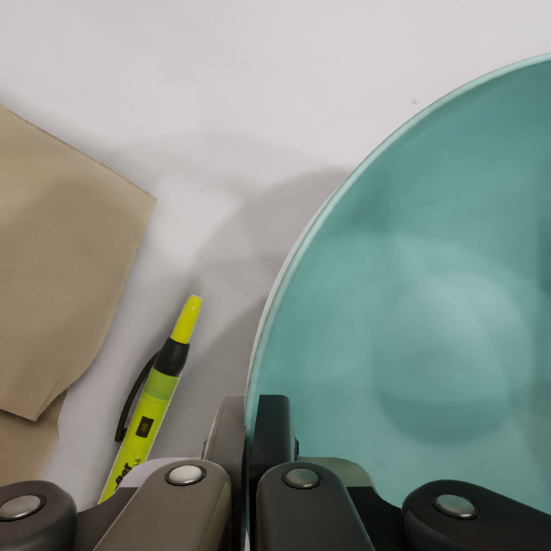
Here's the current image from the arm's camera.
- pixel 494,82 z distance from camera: 8.6 cm
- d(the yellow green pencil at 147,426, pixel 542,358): 16.1 cm
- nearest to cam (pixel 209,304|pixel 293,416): Pixel 293,416
